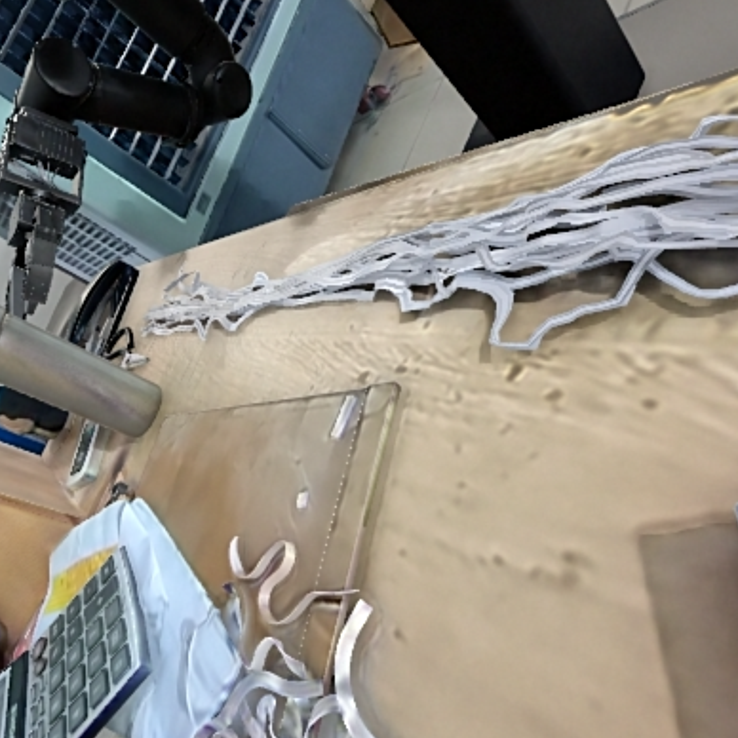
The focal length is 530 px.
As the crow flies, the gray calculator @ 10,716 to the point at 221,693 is 21 cm.
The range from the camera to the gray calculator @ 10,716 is 31 cm.
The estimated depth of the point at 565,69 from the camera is 85 cm.
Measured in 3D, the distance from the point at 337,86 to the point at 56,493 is 174 cm.
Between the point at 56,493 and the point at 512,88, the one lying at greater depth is the point at 512,88.
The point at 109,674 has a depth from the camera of 28 cm.
